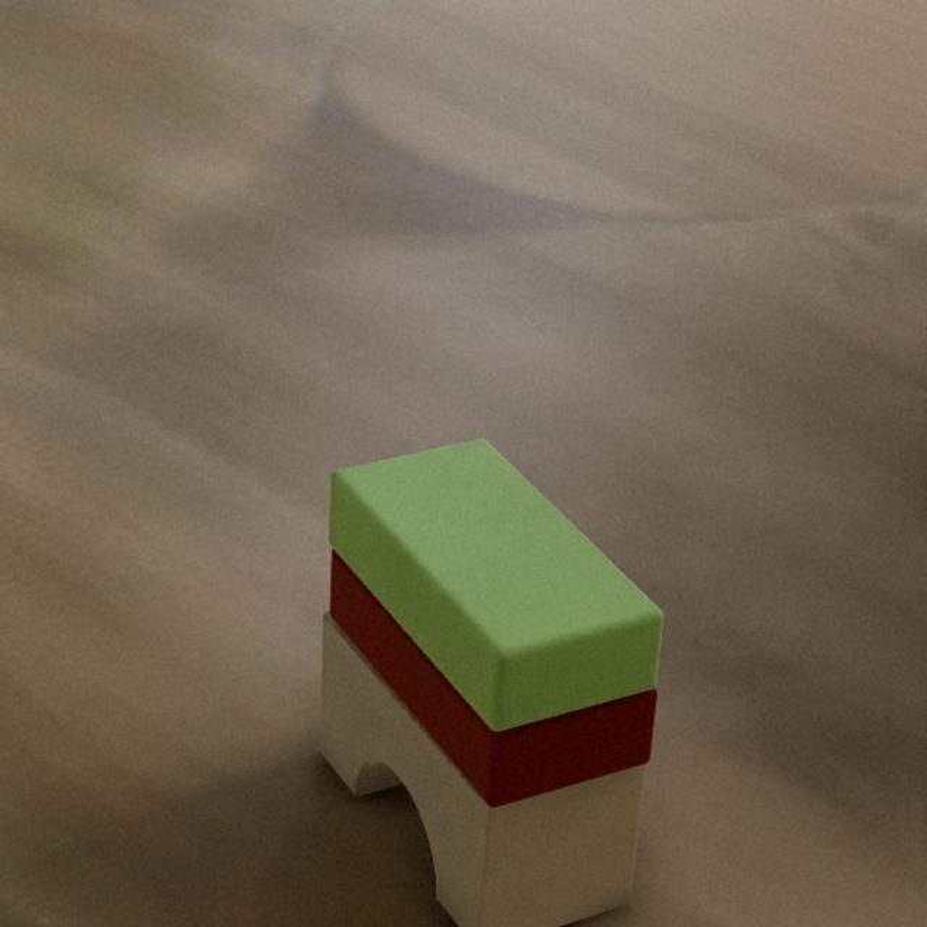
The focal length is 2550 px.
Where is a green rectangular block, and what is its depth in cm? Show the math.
Position in the image: (559, 625)
Edge pixels: (417, 645), (565, 517)
Span in pixels = sqrt((565 - 417)^2 + (645 - 517)^2) = 196 px
Real span: about 3.3 cm
Distance = focal length * real span / span in pixels = 2550 * 3.3 / 196 = 42.9 cm
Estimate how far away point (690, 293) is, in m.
0.63
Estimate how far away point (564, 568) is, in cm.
40.5
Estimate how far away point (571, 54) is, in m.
0.76
